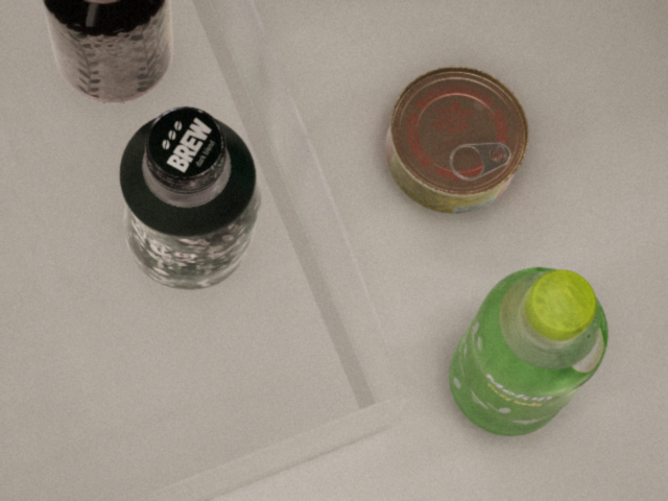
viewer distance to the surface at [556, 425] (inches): 33
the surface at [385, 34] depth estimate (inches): 35
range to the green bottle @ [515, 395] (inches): 29
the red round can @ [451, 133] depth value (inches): 33
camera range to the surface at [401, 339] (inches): 33
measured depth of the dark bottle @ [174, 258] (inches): 31
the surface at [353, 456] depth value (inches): 32
